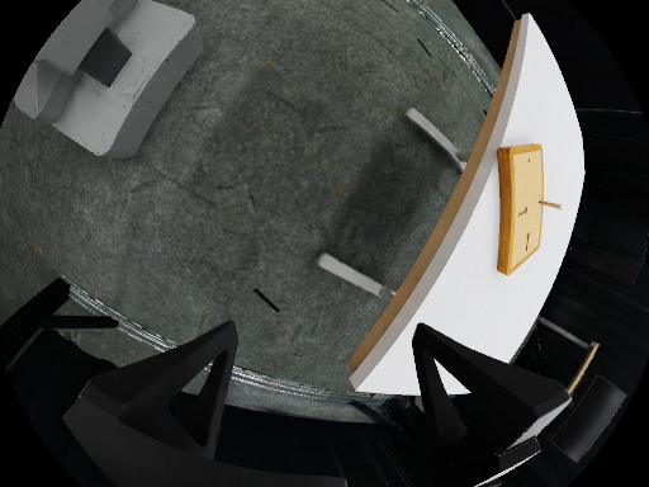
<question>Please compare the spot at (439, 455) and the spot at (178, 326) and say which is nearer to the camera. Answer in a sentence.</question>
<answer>Of the two, the spot at (439, 455) and the spot at (178, 326), the one nearest the camera is the spot at (439, 455).</answer>
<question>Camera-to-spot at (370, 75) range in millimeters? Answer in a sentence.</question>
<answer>The camera is separated from the spot at (370, 75) by 833 mm.</answer>
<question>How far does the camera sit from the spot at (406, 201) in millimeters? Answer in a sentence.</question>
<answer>From the viewpoint of this photo, the spot at (406, 201) is 1055 mm away.</answer>
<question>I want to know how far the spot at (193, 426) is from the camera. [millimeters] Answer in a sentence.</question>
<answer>From where the picture was taken, the spot at (193, 426) is about 68 mm away.</answer>
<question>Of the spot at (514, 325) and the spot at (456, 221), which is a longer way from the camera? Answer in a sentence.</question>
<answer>Of the spot at (514, 325) and the spot at (456, 221), the camera is farther from the spot at (514, 325).</answer>
